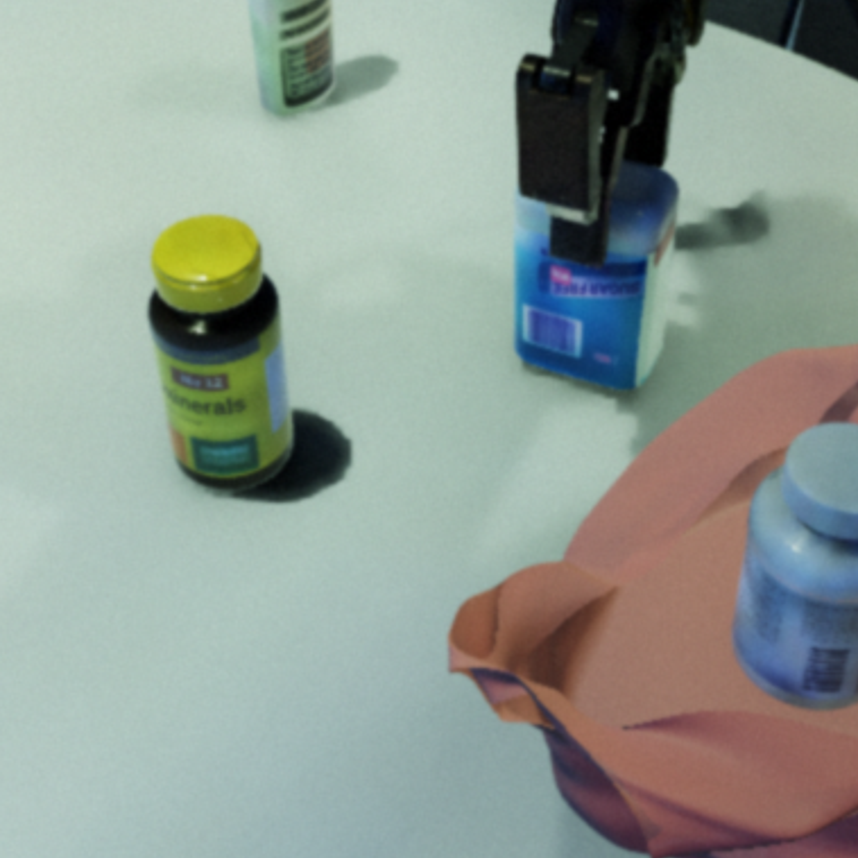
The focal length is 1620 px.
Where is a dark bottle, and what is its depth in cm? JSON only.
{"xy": [211, 390], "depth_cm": 60.7}
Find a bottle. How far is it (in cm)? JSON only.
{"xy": [825, 628], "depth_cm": 52.2}
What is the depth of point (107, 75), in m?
0.880
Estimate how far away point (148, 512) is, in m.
0.642
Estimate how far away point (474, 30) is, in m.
0.896
